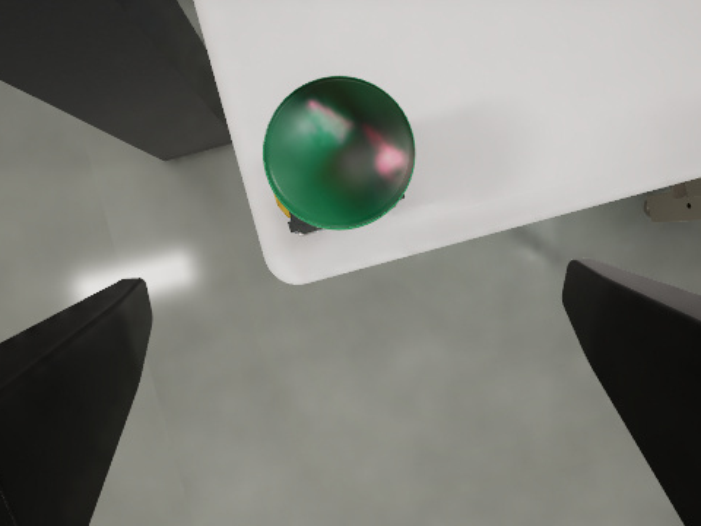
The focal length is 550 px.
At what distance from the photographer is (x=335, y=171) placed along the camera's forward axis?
0.136 metres

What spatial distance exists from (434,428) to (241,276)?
0.463 m

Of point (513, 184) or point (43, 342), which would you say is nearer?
point (43, 342)

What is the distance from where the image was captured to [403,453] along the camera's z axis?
3.420 feet

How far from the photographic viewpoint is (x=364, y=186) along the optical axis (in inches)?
5.38

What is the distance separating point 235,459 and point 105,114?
67.0 cm

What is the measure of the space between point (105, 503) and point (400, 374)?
1.992ft

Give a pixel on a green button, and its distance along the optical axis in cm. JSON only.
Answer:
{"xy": [311, 149], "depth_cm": 13.5}

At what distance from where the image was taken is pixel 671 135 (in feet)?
0.738

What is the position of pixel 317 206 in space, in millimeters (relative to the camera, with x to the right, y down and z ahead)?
(-8, -14, 137)

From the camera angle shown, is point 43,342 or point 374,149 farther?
point 374,149

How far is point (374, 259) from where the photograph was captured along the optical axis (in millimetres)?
221

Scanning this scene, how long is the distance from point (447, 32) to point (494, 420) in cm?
94.5

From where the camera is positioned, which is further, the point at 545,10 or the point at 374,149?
the point at 545,10

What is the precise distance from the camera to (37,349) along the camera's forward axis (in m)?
0.075

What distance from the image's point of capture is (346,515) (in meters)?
1.042

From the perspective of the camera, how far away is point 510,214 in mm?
223

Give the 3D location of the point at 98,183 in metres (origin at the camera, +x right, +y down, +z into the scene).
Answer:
(-0.464, -0.147, 0.993)
